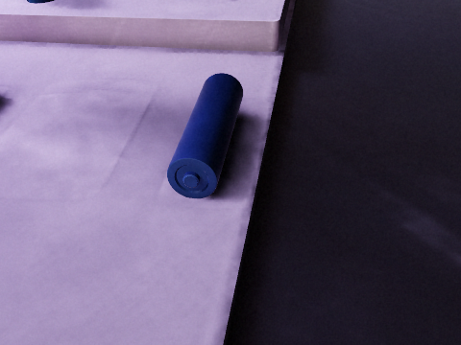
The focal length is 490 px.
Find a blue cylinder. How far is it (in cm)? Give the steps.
Pixel: (202, 165)
Endpoints: (185, 126), (229, 144)
Span in pixels = √((229 − 185)² + (144 − 126)²) = 48 px
True span ≈ 1.4 cm
Depth = focal length × true span ÷ span in pixels = 490 × 1.4 ÷ 48 = 14.3 cm
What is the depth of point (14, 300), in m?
0.116
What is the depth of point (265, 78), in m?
0.193
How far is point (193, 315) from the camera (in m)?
0.109
